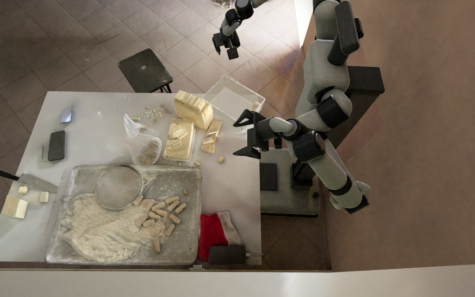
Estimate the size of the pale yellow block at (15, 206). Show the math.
Actual size ~ 9.6 cm
Edge pixels: (4, 204), (25, 209)
Size in pixels = sqrt((25 - 4)**2 + (209 - 204)**2) = 22 px
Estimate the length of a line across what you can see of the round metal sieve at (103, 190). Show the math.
Actual size ~ 15.5 cm
Edge pixels: (97, 180), (115, 209)
Size in pixels = sqrt((115 - 97)**2 + (209 - 180)**2) = 34 px
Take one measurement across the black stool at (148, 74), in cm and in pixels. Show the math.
Actual size ~ 27.8 cm
Edge pixels: (131, 86), (163, 65)
Size in pixels = sqrt((163 - 131)**2 + (86 - 65)**2) = 38 px
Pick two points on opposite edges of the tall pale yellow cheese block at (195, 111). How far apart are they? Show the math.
Actual size ~ 21.1 cm
Edge pixels: (173, 100), (212, 119)
Size in pixels = sqrt((212 - 173)**2 + (119 - 100)**2) = 43 px
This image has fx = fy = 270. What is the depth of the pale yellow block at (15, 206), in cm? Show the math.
Distance from the camera = focal length * actual size / size in pixels = 270 * 9.6 / 22 = 117.8 cm
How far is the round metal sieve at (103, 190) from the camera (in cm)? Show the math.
Distance from the camera = focal length * actual size / size in pixels = 270 * 15.5 / 34 = 123.1 cm
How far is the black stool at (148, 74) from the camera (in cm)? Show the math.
Distance from the camera = focal length * actual size / size in pixels = 270 * 27.8 / 38 = 197.5 cm
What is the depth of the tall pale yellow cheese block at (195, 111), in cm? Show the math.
Distance from the camera = focal length * actual size / size in pixels = 270 * 21.1 / 43 = 132.5 cm
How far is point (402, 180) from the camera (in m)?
1.034
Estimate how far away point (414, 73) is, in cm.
97.6
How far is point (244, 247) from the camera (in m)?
1.119
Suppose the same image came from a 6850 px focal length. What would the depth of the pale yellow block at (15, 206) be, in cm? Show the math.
Distance from the camera = focal length * actual size / size in pixels = 6850 * 9.6 / 22 = 2989.1 cm
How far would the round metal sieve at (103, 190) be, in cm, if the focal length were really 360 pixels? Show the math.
Distance from the camera = focal length * actual size / size in pixels = 360 * 15.5 / 34 = 164.1 cm
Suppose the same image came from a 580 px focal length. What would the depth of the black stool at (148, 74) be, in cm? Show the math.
Distance from the camera = focal length * actual size / size in pixels = 580 * 27.8 / 38 = 424.3 cm
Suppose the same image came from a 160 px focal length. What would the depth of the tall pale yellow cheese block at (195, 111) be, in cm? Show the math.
Distance from the camera = focal length * actual size / size in pixels = 160 * 21.1 / 43 = 78.5 cm
